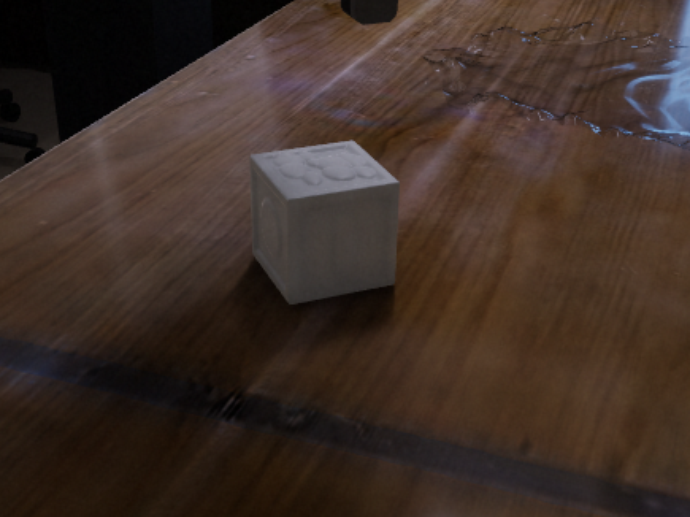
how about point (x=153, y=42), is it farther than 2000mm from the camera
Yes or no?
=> no
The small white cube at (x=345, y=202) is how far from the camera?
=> 476mm
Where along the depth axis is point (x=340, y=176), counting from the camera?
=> 486mm
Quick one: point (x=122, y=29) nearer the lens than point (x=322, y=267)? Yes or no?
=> no
